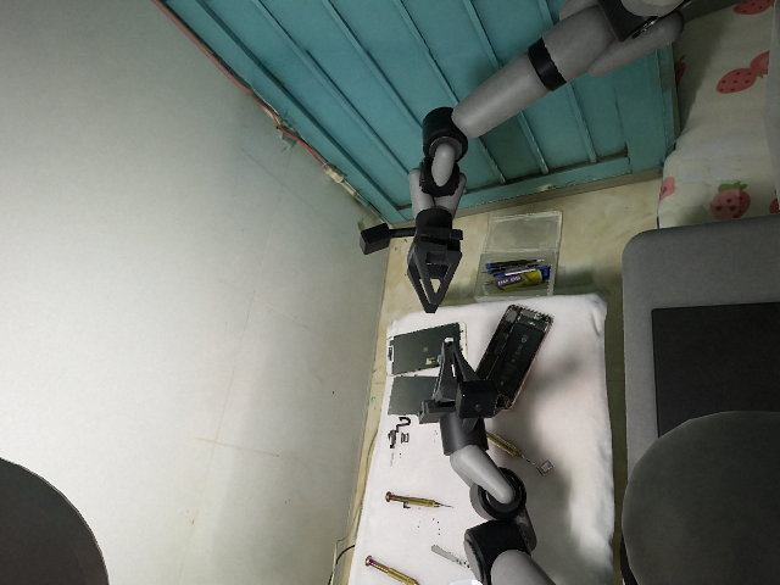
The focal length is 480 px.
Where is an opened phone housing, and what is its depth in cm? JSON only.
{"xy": [508, 366], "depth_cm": 74.8}
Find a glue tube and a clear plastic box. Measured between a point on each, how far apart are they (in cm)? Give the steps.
Glue tube: pixel (530, 277), depth ≈ 105.5 cm
Clear plastic box: pixel (523, 238), depth ≈ 111.8 cm
Gap in the image plane ≈ 9.2 cm
Depth gap = 111.8 - 105.5 = 6.3 cm
Total distance = sqrt(gap in the image plane^2 + depth gap^2) = sqrt(9.2^2 + 6.3^2) = 11.2 cm
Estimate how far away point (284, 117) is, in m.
1.007
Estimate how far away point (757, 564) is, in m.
0.124
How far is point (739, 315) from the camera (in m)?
0.569
